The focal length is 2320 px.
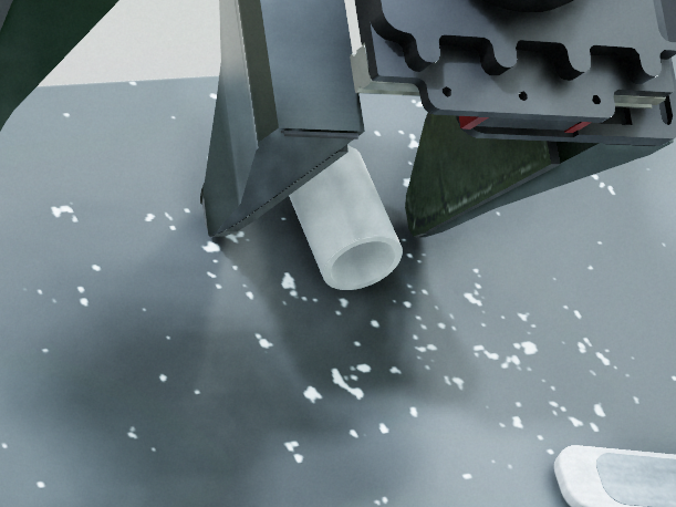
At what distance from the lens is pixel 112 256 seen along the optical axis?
55.9 cm

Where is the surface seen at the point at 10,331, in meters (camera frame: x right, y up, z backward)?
(-0.075, -0.018, -0.529)

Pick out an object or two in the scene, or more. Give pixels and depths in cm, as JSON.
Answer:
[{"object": "short hollow cylinder", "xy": [330, 209], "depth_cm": 57.5}]

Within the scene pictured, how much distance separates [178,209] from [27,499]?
0.106 metres

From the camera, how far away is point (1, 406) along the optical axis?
513 millimetres

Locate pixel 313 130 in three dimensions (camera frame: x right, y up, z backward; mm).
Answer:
(-5, 27, -505)

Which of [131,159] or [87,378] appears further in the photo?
[131,159]

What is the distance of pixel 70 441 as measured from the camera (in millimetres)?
515

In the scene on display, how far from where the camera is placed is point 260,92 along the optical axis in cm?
50.7

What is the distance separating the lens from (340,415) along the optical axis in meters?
0.554

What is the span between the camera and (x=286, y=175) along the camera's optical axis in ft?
1.754

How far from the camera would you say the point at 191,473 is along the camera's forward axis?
52.3 cm

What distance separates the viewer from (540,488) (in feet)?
1.854

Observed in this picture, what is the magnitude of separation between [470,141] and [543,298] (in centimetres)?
5.4

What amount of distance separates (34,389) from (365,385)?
8.7 cm

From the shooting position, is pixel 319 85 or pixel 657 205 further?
pixel 657 205

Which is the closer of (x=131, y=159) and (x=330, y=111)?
(x=330, y=111)

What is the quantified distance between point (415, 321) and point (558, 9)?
0.103 metres
